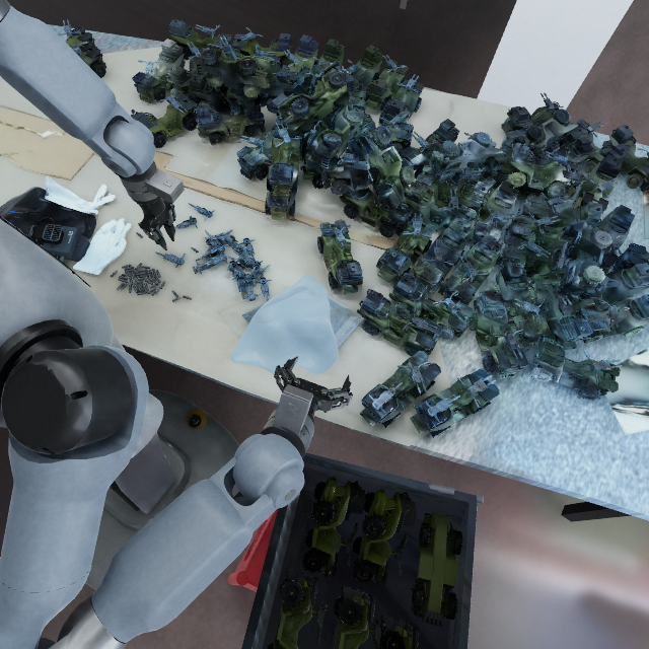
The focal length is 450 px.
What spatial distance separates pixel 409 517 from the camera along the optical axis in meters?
0.853

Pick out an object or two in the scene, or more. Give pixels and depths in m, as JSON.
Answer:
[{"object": "green toy vehicle", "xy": [602, 376], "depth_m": 1.003}]

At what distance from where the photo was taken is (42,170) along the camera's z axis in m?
1.246

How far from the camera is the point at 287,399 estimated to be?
63.3 cm

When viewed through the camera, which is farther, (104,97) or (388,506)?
(388,506)

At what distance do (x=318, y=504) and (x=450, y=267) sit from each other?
2.223ft

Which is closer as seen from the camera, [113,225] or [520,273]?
[520,273]

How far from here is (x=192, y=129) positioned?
1352 millimetres

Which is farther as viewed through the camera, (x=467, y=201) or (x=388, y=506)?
(x=467, y=201)

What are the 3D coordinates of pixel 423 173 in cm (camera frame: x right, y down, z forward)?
(27.7, -42.2, 124.9)

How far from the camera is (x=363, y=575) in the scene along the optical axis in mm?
883

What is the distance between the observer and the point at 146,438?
0.854 meters

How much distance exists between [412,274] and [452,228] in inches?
6.02

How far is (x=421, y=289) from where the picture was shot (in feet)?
3.529

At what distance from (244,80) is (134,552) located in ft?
3.644

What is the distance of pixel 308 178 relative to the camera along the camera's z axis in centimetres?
127.1

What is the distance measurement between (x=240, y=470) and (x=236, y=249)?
69.2 centimetres

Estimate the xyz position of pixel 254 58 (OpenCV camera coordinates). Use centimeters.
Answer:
(-18.2, -68.6, 114.7)
